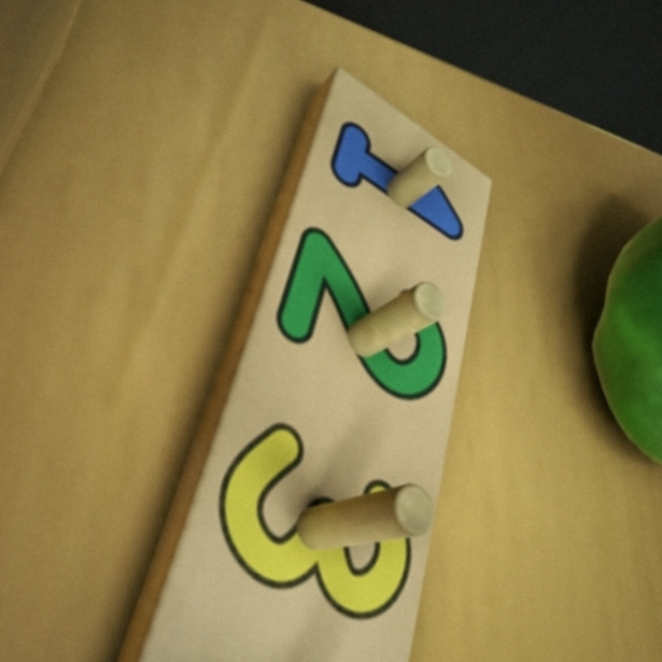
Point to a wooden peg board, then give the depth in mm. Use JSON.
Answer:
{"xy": [327, 574], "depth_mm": 137}

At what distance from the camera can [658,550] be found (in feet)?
0.664

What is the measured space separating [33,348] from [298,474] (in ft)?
0.178

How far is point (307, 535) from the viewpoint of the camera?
13.3 centimetres

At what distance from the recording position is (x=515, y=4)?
0.252 m

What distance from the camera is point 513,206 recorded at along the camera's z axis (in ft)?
0.716

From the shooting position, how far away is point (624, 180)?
251 mm

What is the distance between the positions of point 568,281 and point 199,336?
0.387 feet

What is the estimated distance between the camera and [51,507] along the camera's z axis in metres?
0.130

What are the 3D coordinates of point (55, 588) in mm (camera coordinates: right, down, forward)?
(-47, 44, 126)

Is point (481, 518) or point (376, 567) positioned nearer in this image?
point (376, 567)

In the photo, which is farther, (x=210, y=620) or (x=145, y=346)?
(x=145, y=346)

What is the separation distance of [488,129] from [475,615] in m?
0.137

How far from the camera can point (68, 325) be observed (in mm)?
142

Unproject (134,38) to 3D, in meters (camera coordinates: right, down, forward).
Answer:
(-0.045, -0.067, 0.170)

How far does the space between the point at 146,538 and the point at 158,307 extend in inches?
1.79

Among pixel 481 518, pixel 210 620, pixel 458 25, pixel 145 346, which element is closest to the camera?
pixel 210 620

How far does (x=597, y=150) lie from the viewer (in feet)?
0.817
